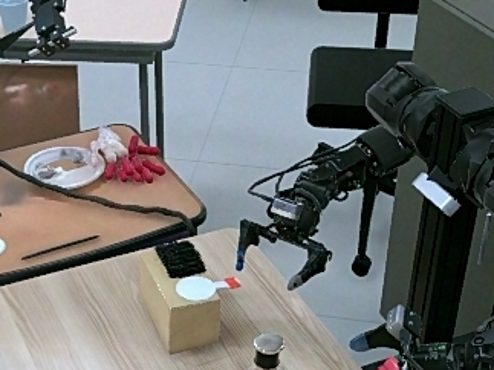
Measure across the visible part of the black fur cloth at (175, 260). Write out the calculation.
Actual size ~ 7.5 cm
Edge pixels: (162, 263), (200, 255)
Size in the image = sqrt((200 - 162)**2 + (263 - 255)**2) = 39 px
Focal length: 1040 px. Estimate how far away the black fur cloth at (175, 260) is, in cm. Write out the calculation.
Depth = focal length * actual size / size in the image = 1040 * 7.5 / 39 = 200.0 cm
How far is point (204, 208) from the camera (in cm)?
224.5
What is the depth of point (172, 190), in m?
2.309
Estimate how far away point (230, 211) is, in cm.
354.7
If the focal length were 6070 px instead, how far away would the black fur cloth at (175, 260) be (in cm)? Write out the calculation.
Depth = focal length * actual size / size in the image = 6070 * 7.5 / 39 = 1167.3 cm
